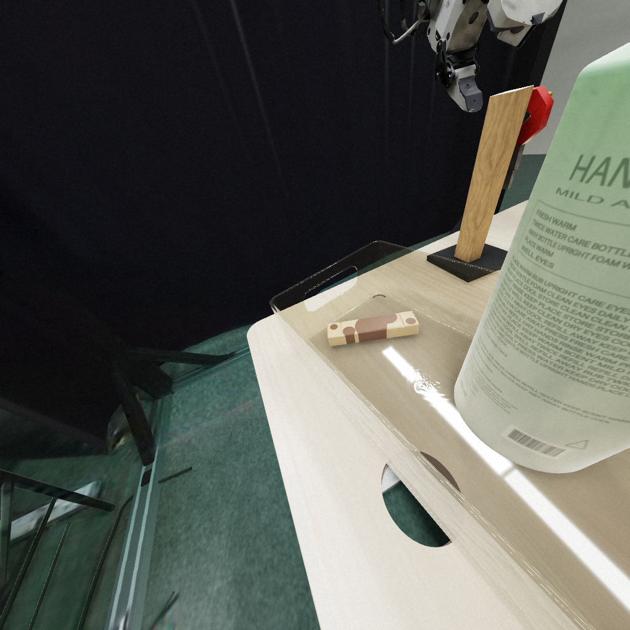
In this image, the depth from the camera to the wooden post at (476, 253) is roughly 0.286 meters.
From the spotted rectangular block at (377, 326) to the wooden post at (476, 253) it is 0.188 meters.
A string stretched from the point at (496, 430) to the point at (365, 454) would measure 0.087 meters.
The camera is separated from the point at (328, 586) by 0.120 meters.
